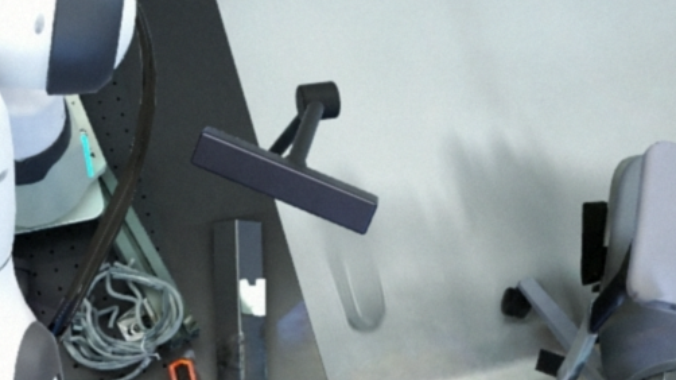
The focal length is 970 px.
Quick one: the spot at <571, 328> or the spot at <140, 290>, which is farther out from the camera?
spot at <571, 328>
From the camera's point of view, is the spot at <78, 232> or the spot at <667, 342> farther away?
spot at <667, 342>
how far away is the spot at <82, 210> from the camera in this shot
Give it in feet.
3.9
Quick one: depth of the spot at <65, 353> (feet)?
3.8
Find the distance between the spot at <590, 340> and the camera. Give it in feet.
4.6
